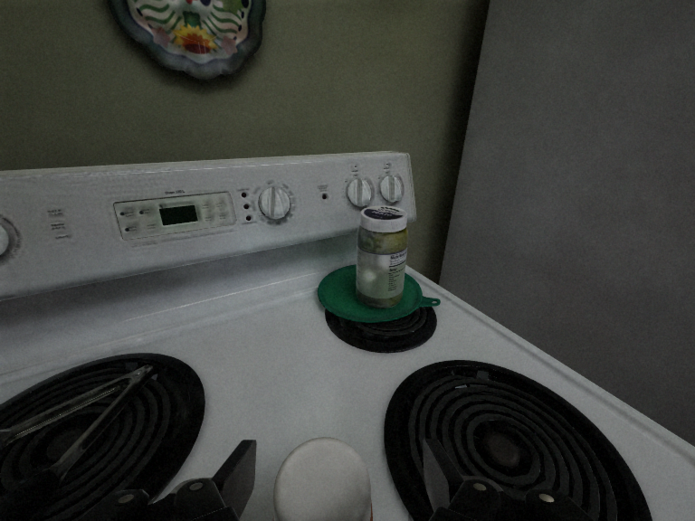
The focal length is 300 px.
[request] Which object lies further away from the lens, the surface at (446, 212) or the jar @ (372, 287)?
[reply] surface at (446, 212)
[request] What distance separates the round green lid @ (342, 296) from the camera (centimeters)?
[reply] 54.7
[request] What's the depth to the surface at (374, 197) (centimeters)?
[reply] 57.1
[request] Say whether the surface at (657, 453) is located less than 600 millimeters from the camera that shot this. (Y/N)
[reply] Y
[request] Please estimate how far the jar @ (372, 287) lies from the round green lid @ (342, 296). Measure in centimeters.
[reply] 7.9
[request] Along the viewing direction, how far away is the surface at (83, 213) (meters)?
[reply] 0.372
